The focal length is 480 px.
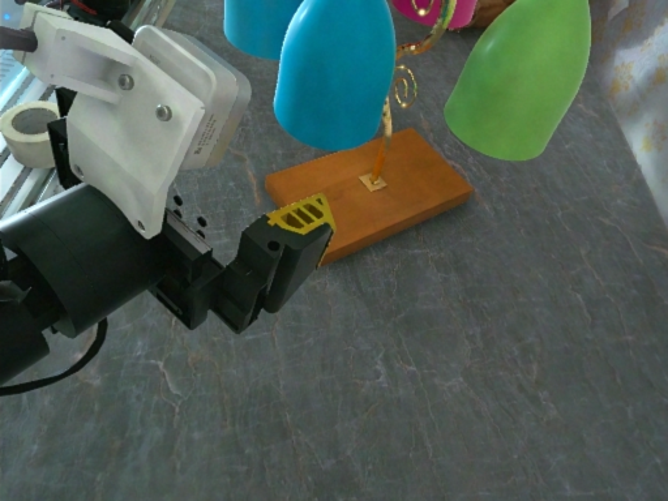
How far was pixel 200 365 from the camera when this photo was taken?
0.406 meters

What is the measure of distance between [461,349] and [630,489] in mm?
175

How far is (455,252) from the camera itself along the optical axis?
526mm

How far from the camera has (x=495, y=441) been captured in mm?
407

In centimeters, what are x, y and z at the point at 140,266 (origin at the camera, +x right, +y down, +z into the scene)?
(-8.5, 0.7, 21.0)

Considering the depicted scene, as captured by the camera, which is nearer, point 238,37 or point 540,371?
point 238,37

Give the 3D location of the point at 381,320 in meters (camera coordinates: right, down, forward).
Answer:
(0.046, 0.067, 0.461)

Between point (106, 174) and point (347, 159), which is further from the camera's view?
point (347, 159)

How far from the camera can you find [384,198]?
0.528 metres

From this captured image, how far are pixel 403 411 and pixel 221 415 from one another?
0.503ft

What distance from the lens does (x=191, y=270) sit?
0.207 meters

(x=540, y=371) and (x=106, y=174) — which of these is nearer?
(x=106, y=174)

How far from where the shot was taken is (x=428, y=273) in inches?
19.81

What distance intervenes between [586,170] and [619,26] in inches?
12.06

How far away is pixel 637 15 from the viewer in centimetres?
73.4

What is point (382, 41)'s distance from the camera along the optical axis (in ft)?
0.962

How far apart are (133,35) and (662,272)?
0.604 meters
